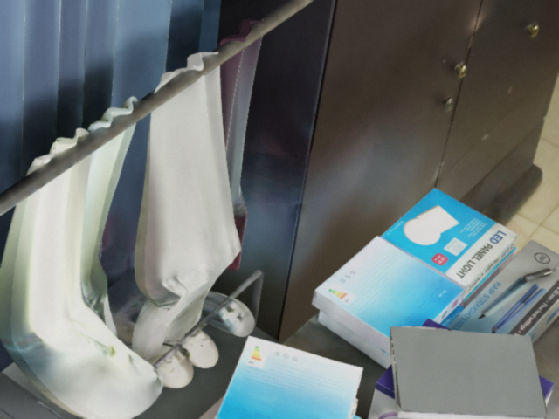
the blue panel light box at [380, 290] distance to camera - 2.44 m
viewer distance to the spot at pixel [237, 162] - 2.51 m
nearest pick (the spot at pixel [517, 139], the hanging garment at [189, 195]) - The hanging garment at [189, 195]
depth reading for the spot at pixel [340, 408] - 2.09 m
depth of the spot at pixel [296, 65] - 2.60 m
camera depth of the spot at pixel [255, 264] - 2.95 m
